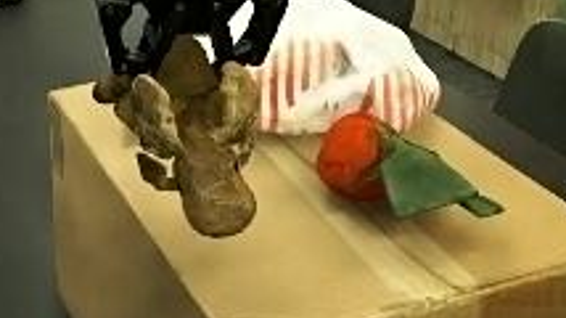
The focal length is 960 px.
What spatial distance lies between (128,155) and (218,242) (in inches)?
6.51

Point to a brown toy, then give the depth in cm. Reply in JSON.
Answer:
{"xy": [197, 117], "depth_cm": 66.7}

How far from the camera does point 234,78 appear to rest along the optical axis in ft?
2.188

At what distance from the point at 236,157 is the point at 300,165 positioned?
0.244m

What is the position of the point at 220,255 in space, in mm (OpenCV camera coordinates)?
(-49, 75, 751)

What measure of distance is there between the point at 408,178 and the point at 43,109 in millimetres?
949

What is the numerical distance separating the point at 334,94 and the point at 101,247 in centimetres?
26.3

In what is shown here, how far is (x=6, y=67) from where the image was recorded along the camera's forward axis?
5.617 feet

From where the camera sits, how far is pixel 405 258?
76.4cm

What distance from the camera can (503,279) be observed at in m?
0.748

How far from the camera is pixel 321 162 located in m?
0.823

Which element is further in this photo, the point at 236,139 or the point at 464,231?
the point at 464,231

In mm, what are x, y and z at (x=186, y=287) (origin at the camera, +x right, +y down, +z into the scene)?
(-72, 95, 714)

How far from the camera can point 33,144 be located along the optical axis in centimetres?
145.5

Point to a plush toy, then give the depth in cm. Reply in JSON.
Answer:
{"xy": [361, 162], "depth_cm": 80.1}

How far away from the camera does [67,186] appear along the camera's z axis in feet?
3.268

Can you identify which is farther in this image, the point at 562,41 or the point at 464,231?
the point at 562,41

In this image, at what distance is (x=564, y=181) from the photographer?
148.8 cm
